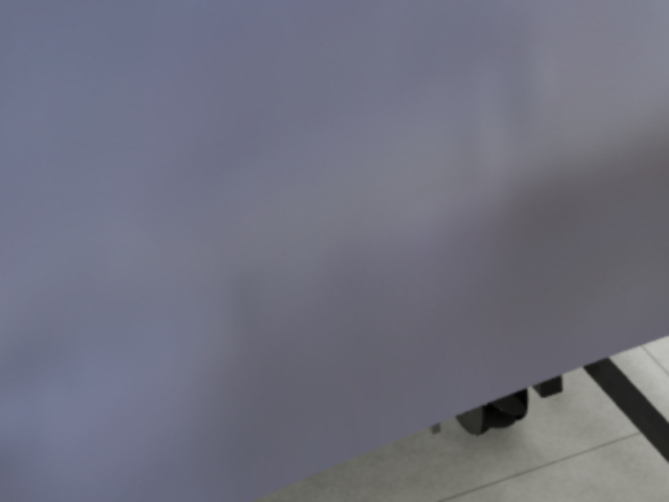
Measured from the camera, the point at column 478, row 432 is 3.25 m away.
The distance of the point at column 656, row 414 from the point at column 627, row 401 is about 0.05 m.
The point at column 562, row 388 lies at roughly 3.36 m from the camera.
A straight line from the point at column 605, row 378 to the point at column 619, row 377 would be 0.02 m long.
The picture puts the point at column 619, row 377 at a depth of 3.13 m.
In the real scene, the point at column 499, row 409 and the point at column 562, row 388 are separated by 0.10 m, point to point.
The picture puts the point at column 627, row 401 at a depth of 3.09 m.
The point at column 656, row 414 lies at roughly 3.06 m from the camera.
